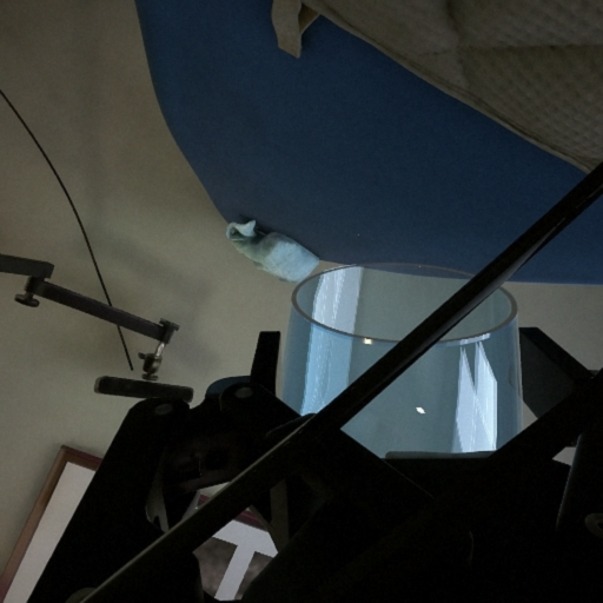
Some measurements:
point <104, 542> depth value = 7 centimetres.
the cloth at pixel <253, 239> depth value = 71 centimetres.
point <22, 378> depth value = 89 centimetres.
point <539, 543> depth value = 7 centimetres.
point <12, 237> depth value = 88 centimetres.
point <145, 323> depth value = 82 centimetres.
